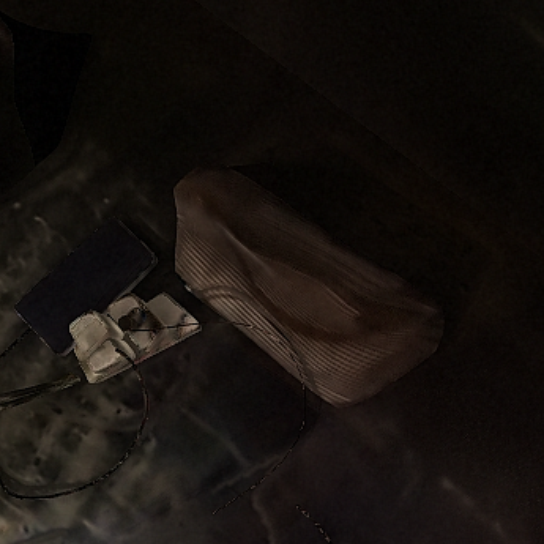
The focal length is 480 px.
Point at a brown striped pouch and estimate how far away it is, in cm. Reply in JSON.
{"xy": [289, 257], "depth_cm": 35.2}
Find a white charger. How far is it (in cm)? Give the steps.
Position in the image: (141, 314)
Endpoints: (116, 299), (160, 343)
Apparent span = √((160 - 116)² + (343 - 299)²) = 62 px
Real span ≈ 5.6 cm
Depth = focal length · real span / apparent span = 480 · 5.6 / 62 = 43.4 cm
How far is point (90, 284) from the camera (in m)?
0.460
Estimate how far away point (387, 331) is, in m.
0.399
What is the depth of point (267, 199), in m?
0.350
